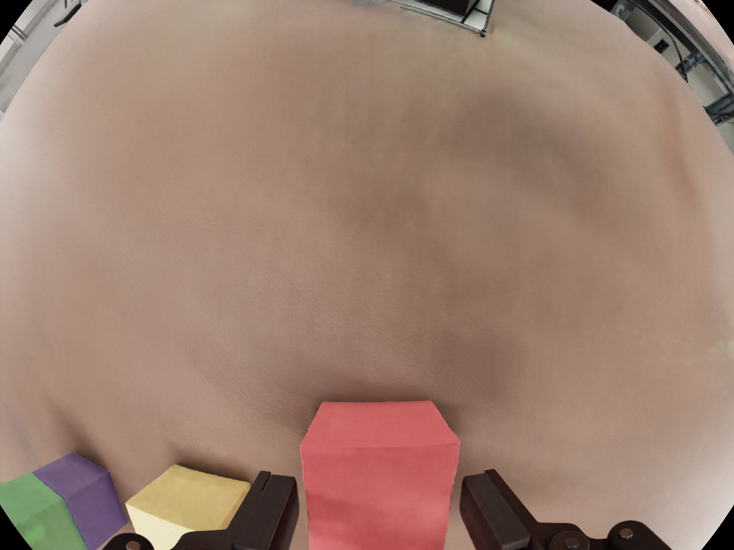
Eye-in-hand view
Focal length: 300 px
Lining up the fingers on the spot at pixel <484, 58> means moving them 8.5 cm right and 26.4 cm up.
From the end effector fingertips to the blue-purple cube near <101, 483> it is 23.7 cm.
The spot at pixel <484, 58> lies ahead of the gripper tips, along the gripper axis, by 4.4 cm.
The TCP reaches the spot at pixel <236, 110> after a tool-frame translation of 9.5 cm left, 21.1 cm up and 4.4 cm forward.
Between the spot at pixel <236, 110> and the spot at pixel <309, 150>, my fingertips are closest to the spot at pixel <309, 150>.
